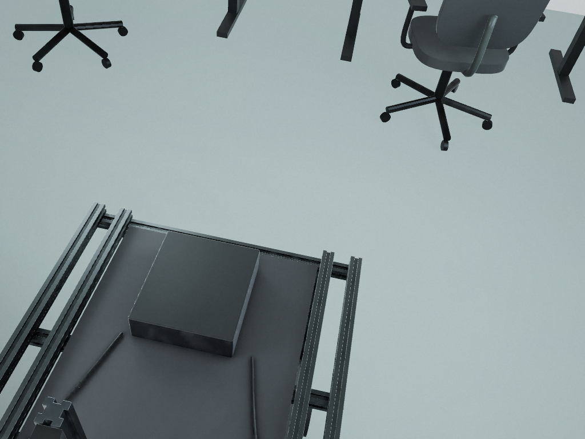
distance camera the black box at pixel 192,294
Answer in a sentence. In camera coordinates, the black box at pixel 192,294 has a depth of 1238 mm.
Estimate, in the real 3D scene, the distance from the black box at pixel 192,294 to the point at 141,385. Answer in a sentence. The distance separating the black box at pixel 192,294 and the point at 141,385 is roughly 215 mm.
What is the distance between the point at 166,390 and the point at 168,411, measured point to point? Answer in a sentence. Taking depth into account, the point at 166,390 and the point at 168,411 are 47 mm apart.
Camera distance of the point at 113,396? Tell me briefly. The point at 113,396 sits 1133 mm from the camera.
